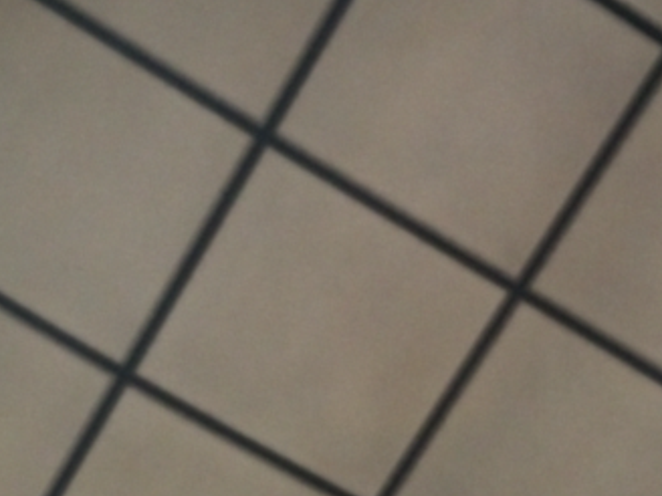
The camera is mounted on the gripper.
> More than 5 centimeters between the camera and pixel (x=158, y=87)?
Yes.
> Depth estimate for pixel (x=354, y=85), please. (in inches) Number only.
4.3
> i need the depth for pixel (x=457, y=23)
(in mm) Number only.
107
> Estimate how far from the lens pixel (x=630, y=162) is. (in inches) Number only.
4.3
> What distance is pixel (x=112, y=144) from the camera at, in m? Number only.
0.111
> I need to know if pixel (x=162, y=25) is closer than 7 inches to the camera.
Yes.
